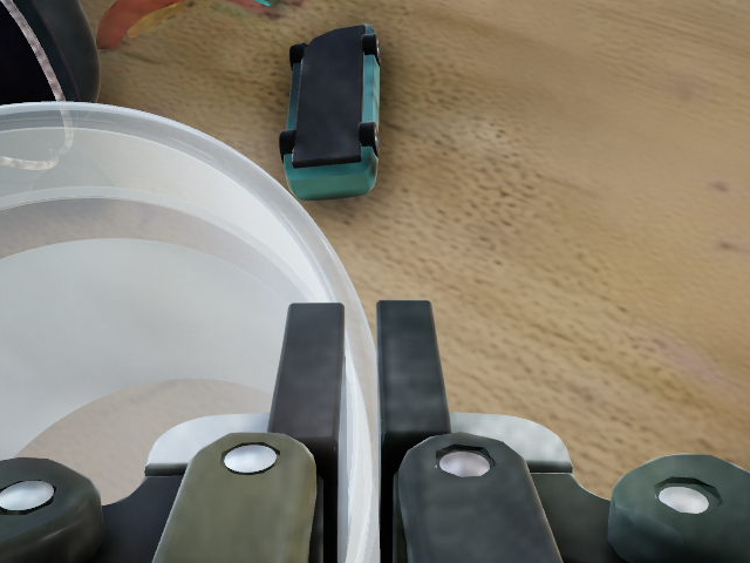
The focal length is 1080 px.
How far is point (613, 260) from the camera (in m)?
0.294
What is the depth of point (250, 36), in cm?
36.1
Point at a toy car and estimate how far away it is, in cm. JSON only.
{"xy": [347, 89], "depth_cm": 32.0}
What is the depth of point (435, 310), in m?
0.296
